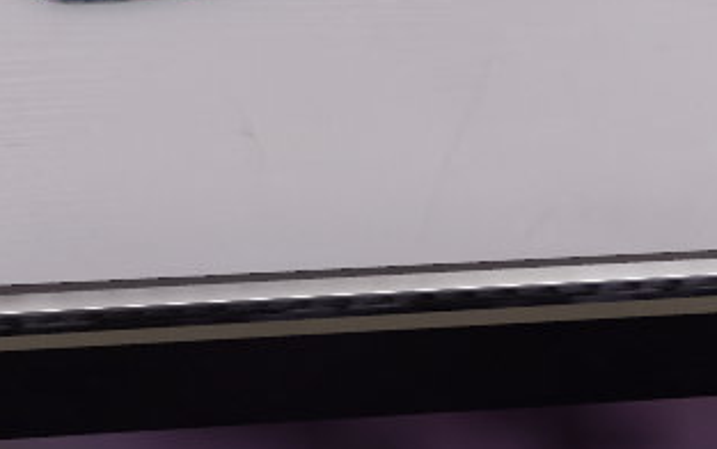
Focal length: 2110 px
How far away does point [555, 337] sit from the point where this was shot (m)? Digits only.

1.765

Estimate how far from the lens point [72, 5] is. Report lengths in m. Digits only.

0.993

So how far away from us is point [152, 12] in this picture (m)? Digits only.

0.996

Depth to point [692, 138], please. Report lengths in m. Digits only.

1.002

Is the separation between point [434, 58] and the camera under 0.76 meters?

no

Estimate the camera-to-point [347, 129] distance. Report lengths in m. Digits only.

0.985

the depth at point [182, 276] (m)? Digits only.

0.950

